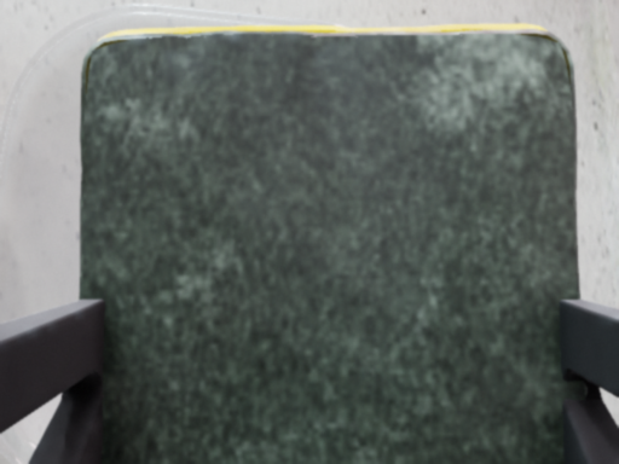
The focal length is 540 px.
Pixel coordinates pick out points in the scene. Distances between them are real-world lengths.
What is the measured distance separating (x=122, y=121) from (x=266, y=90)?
23mm

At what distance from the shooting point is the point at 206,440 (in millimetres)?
82

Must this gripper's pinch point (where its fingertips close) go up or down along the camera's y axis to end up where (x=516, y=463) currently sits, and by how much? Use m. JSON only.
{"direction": "down", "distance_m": 0.018}

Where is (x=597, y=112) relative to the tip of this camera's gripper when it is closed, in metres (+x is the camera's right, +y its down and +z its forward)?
(0.104, -0.061, 0.107)

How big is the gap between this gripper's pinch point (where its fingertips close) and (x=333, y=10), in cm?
15.6

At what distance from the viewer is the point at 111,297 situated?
82mm

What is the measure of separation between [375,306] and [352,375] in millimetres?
11

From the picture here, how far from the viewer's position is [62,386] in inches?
2.71

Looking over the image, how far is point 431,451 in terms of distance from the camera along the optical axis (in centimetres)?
8.1

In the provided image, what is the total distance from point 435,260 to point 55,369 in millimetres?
55

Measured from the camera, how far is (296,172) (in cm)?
8.3

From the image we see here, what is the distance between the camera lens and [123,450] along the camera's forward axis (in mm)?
81

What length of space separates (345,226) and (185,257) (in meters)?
0.025

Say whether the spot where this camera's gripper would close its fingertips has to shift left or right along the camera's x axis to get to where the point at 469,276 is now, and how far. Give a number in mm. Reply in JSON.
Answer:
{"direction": "right", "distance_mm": 21}

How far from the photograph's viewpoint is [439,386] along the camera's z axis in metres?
0.081

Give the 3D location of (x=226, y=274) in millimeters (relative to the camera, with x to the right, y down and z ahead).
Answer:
(-13, 7, 83)

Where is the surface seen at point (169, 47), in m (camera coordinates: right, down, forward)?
(-0.022, -0.028, 0.083)

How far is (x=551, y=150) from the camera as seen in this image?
83 millimetres

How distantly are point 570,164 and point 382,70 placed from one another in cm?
3.2

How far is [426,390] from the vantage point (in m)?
0.081

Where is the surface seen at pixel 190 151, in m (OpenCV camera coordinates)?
(-0.018, -0.012, 0.083)

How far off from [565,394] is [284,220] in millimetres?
49
